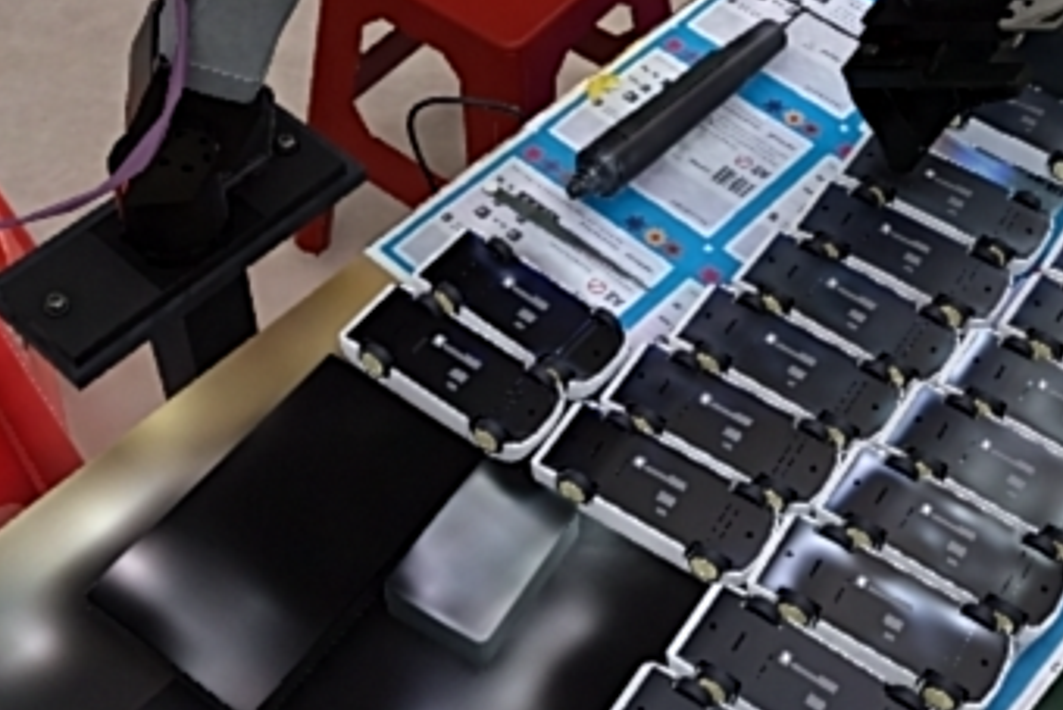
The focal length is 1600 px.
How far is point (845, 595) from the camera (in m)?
0.797
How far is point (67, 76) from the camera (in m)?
2.108
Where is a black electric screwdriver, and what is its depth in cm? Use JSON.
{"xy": [617, 161], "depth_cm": 98.6}
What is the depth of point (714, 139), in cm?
104.5
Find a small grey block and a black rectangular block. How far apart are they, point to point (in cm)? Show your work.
Small grey block: at (483, 577), depth ≈ 80.8 cm
Black rectangular block: at (317, 511), depth ≈ 83.8 cm
Offset in the image plane ≈ 9.2 cm
Depth offset = 83.8 - 80.8 = 3.0 cm
Straight-line distance = sqrt(offset in the image plane^2 + depth offset^2) = sqrt(9.2^2 + 3.0^2) = 9.7 cm
